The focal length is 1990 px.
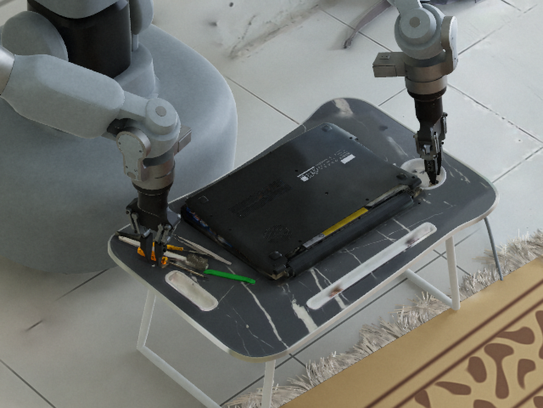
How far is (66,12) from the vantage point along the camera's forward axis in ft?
11.56

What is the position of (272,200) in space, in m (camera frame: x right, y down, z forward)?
(0.002, -0.007, 3.500)

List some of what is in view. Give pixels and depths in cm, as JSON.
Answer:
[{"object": "silver tweezers", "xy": [198, 246], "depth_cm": 343.4}, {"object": "green plastic spudger", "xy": [222, 275], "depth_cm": 339.1}, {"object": "white cleaning brush", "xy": [189, 261], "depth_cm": 340.8}, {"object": "black laptop", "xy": [257, 198], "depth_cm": 350.3}]

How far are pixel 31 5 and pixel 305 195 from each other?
2.004 feet

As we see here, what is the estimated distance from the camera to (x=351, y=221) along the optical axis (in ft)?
11.40

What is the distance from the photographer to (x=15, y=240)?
366.4 centimetres

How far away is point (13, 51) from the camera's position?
3.61 meters

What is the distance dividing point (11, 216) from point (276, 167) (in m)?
0.49

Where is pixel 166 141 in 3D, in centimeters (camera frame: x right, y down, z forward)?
(-16.7, -9.9, 317.1)

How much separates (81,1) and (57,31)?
0.09m

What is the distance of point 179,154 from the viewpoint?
3.68 meters

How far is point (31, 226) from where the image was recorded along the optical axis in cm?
361.8

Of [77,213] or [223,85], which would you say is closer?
[77,213]

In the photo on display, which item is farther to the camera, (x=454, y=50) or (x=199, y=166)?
(x=199, y=166)

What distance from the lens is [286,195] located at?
11.507 feet

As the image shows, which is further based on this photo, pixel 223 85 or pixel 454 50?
pixel 223 85

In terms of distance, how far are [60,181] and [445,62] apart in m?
0.73

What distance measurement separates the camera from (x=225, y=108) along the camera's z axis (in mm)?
3786
